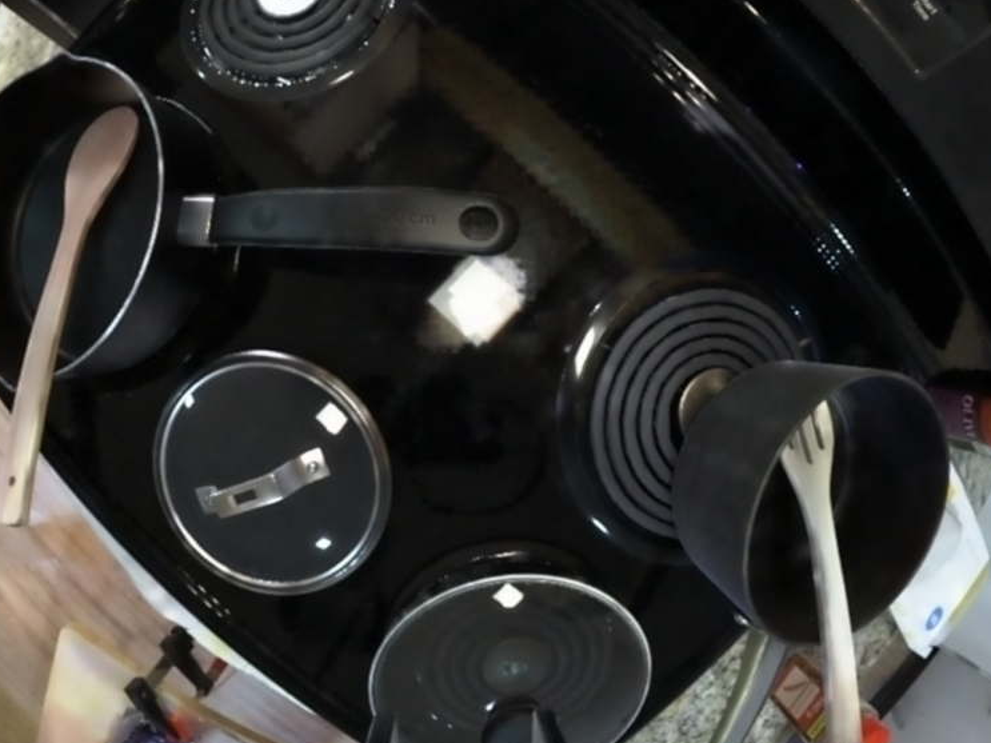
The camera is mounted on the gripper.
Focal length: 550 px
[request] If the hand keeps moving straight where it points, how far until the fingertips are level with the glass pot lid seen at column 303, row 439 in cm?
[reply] 19.3 cm.
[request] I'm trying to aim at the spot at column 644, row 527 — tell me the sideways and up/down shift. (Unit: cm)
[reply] Right 13.7 cm, up 2.4 cm.
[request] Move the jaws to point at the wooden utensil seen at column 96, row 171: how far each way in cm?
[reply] Left 25.0 cm, up 26.5 cm.
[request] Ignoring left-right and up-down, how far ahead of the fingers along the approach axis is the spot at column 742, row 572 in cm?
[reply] 10.6 cm.
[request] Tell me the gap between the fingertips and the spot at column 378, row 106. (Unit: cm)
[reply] 36.6 cm.
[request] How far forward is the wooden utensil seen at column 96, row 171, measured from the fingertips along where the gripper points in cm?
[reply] 12.9 cm.
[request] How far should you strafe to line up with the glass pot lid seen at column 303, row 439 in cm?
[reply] Left 10.3 cm.
